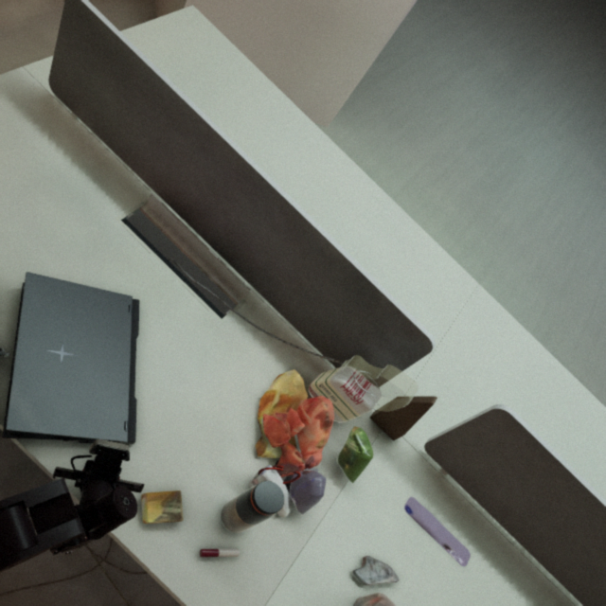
> More than 2 m between the camera and the yellow block seen at (167, 505)? (Y/N)
N
> Kindly provide the distance between the white printed package seen at (352, 389) and the dark laptop seen at (56, 343). Measure in m. Tell me briefly.
Around 0.68 m.
> Which is farther out, the dark laptop seen at (56, 343) or the flat purple strip seen at (412, 504)? Tell me briefly.
The flat purple strip is the farther one.
> Pick the nearer of the surface at (58, 68) and the surface at (324, 135). Tell me briefly.
The surface at (58, 68) is closest.
> Not the pixel distance, the real one: how far is the yellow block seen at (167, 505) from the flat purple strip seen at (412, 504) (m)? Tell me briefly.
0.65 m or so.
> Please report the distance between the lens and the surface at (561, 497). Measure in m. Tell me briefly.
I'd estimate 1.54 m.
> Is the surface at (284, 329) or is the surface at (302, 604) the farther one from the camera? Tell me briefly.
Farther: the surface at (284, 329)
